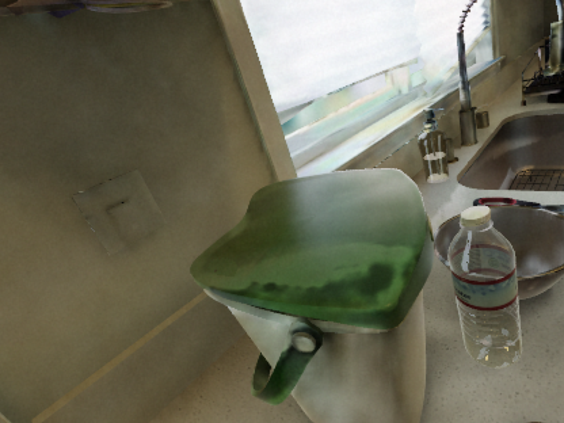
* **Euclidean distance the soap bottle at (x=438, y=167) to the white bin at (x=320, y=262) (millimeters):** 691
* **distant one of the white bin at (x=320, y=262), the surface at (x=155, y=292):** surface at (x=155, y=292)
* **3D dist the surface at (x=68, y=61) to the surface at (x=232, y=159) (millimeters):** 229
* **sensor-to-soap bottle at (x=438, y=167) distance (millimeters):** 823
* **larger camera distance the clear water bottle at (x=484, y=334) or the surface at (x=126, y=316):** surface at (x=126, y=316)
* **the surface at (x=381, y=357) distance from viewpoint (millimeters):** 251
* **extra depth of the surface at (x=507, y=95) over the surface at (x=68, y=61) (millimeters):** 996
